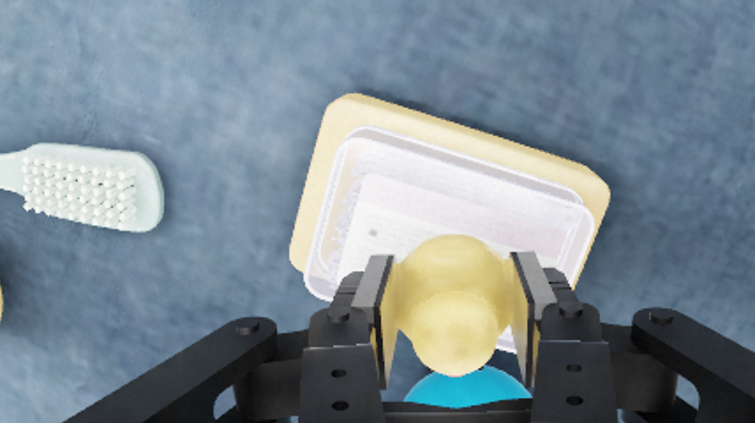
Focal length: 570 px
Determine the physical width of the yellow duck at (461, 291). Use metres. 0.032 metres
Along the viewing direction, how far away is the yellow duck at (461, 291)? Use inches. 5.5 inches
